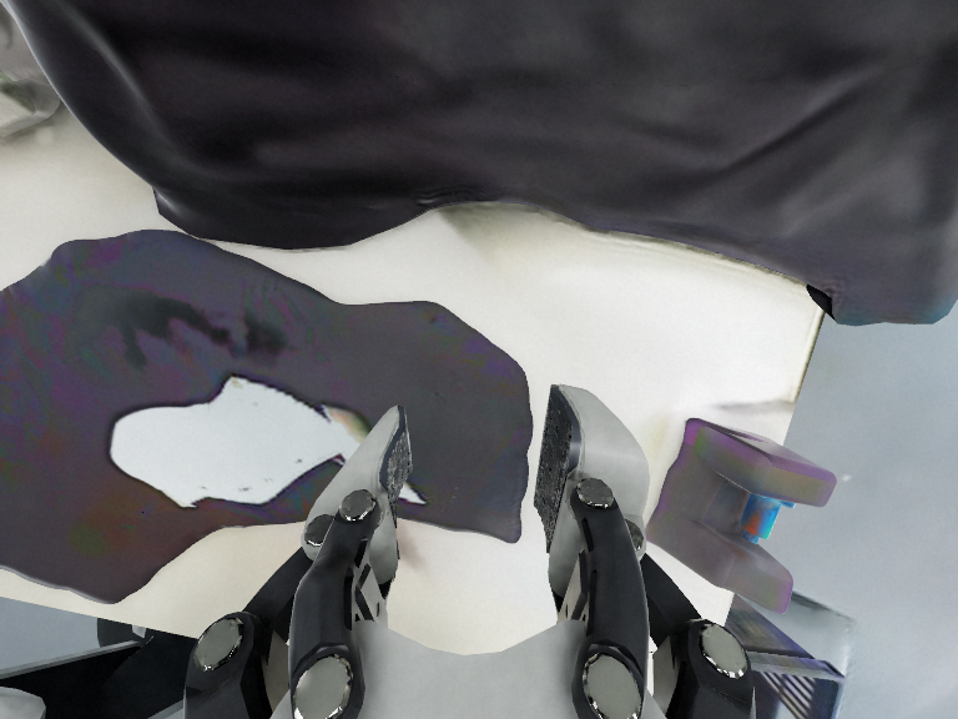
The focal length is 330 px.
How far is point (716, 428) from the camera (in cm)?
26.9
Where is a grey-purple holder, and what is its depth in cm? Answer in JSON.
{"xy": [740, 477], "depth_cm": 24.1}
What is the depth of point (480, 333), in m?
0.286
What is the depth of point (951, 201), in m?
0.231
